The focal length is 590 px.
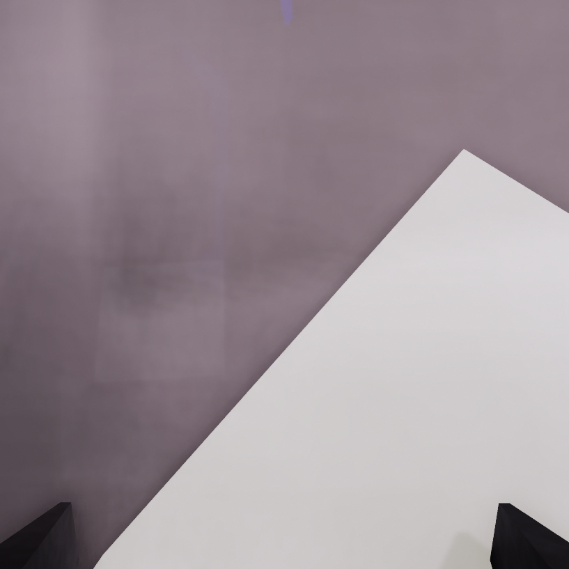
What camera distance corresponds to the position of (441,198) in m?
0.114

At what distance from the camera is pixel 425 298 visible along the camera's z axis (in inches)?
4.10

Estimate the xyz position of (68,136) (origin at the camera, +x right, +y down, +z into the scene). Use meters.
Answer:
(-0.046, -0.032, 0.127)

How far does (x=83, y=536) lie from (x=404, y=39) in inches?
4.77

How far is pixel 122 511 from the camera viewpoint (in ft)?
0.299

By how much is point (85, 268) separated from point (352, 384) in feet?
0.181

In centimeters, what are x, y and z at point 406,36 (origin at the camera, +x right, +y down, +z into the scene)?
(2.8, -5.6, 13.7)

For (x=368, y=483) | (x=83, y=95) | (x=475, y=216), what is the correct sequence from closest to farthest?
(x=368, y=483), (x=475, y=216), (x=83, y=95)

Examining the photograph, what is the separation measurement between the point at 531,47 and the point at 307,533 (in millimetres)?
114

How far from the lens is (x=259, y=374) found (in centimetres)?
10.1

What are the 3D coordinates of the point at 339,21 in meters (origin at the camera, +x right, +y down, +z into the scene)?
(0.013, -0.061, 0.140)

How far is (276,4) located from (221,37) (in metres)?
0.016

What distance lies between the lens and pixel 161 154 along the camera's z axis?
0.407ft

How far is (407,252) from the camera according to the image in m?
0.108

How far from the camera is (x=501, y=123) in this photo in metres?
0.124

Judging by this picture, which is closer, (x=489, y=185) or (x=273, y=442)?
(x=273, y=442)

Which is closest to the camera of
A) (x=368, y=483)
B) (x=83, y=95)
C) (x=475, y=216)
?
(x=368, y=483)

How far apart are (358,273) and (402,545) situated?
1.82 inches

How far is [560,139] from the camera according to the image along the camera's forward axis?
12.2 centimetres

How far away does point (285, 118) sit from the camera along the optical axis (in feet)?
0.418

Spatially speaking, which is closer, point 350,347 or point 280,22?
point 350,347

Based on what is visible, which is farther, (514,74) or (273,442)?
(514,74)

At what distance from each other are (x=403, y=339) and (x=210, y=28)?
3.48 inches
